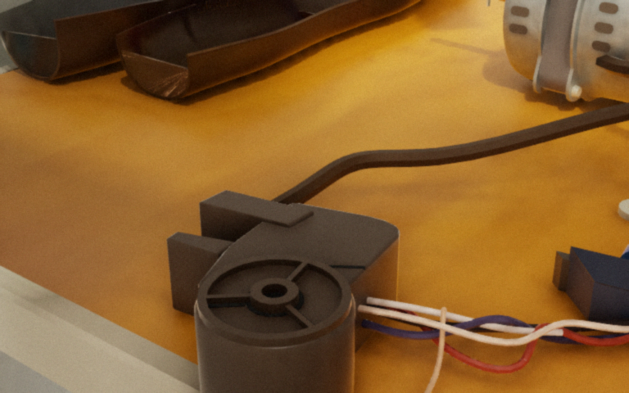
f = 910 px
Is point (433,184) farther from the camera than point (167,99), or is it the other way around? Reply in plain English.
Point (167,99), I'd say.

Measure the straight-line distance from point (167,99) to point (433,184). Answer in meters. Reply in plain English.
They're about 0.155 metres apart.

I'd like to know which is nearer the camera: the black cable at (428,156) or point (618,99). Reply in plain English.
The black cable at (428,156), I think.

